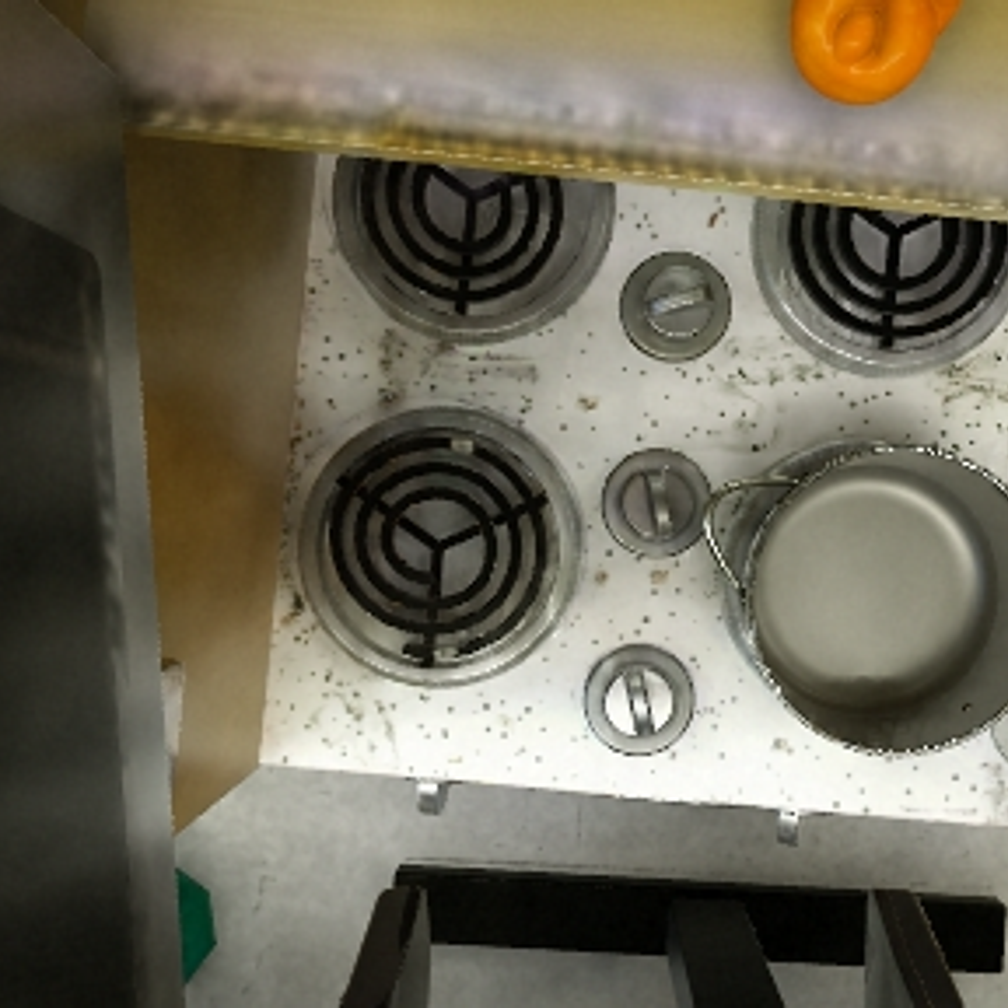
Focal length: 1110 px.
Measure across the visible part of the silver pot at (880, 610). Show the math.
Physical size ~ 13.0 cm
Opposite edges: (841, 455), (962, 743)
Apparent size = sqrt((962 - 841)**2 + (743 - 455)**2) = 312 px
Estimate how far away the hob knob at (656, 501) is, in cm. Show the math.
Physical size ~ 3.4 cm
Opposite edges: (656, 466), (656, 538)
Apparent size = 538 - 466 = 72 px
Depth = focal length * physical size / apparent size = 1110 * 3.4 / 72 = 52.4 cm
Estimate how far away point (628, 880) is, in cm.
108.3
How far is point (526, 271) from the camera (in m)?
0.518
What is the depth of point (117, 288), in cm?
27.3
